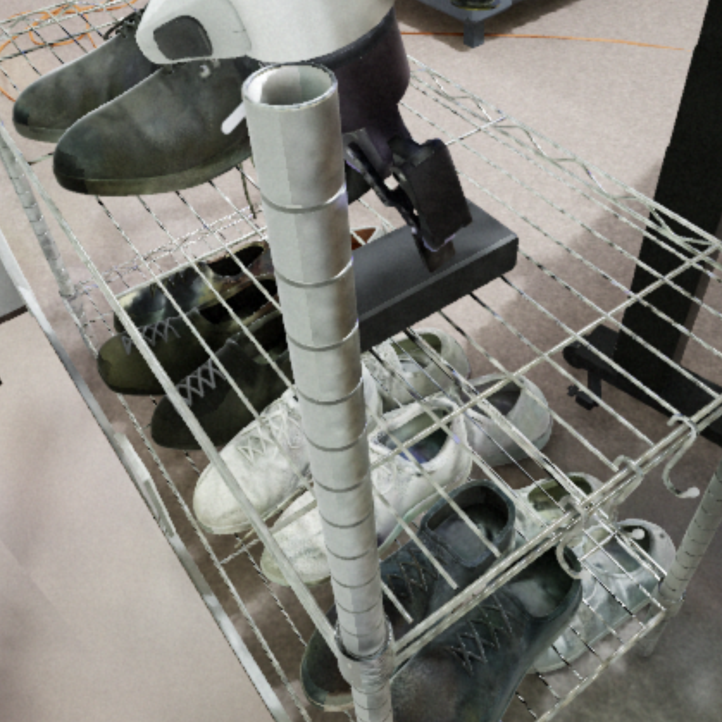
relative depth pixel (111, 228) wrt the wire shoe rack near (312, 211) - 1393 mm.
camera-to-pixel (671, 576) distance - 816 mm.
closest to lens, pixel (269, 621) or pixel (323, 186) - Pixel (323, 186).
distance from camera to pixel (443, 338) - 1173 mm.
